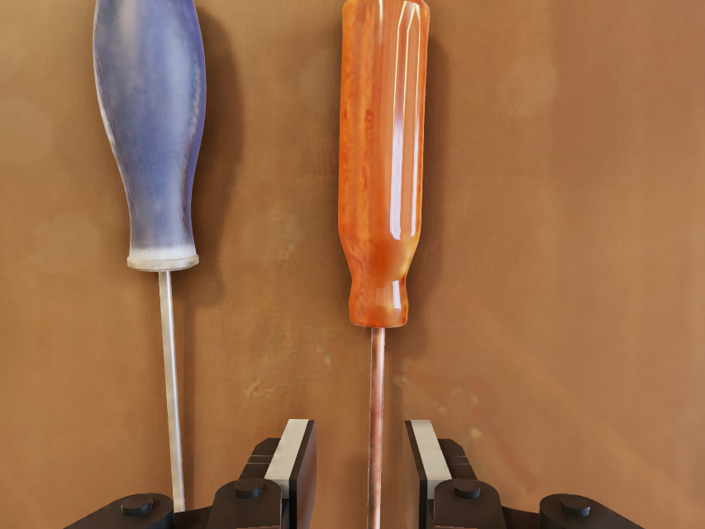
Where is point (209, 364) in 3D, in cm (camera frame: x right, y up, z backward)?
(-4.4, -3.1, -17.7)

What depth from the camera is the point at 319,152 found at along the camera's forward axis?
17.2 centimetres

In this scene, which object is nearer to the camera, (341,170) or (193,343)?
(341,170)

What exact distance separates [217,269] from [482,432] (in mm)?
97

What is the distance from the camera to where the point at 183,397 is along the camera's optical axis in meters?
0.178

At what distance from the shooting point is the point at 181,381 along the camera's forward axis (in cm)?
17.8

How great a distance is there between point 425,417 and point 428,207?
65 millimetres

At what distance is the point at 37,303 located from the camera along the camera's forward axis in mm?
176

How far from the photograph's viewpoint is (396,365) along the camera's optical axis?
177mm

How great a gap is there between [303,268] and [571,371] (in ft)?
0.294

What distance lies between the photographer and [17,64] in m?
0.171

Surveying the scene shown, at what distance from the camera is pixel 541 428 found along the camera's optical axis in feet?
0.583

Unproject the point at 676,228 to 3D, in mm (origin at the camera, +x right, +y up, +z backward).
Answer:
(100, 11, -173)

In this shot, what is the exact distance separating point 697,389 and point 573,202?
7.2 cm

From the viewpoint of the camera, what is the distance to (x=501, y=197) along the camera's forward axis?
0.567 feet

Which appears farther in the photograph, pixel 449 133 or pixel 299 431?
pixel 449 133

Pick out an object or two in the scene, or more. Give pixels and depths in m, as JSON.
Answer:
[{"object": "orange handled screwdriver", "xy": [371, 123], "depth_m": 0.149}, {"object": "blue handled screwdriver", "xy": [169, 68], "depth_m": 0.146}]
